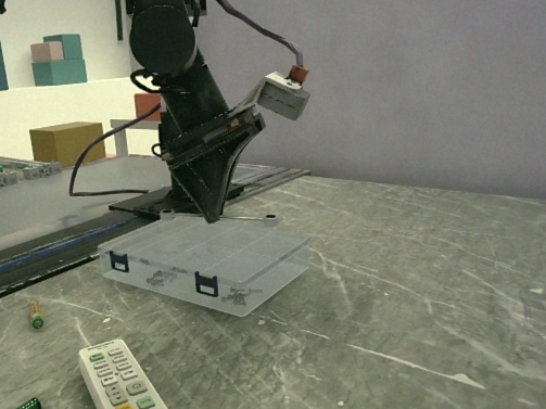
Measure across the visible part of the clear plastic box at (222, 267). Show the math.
Actual size: about 21.0 cm
Edges: (97, 246), (292, 279)
Apparent size = sqrt((292 - 97)^2 + (279 - 246)^2) = 198 px
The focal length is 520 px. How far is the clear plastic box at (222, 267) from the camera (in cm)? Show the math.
Depth = focal length * actual size / apparent size = 520 * 21.0 / 198 = 55.2 cm
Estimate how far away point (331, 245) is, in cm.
62.1
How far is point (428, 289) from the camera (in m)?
0.494
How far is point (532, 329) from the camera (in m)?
0.415
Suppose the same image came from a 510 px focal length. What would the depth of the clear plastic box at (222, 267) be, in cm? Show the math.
Depth = focal length * actual size / apparent size = 510 * 21.0 / 198 = 54.1 cm
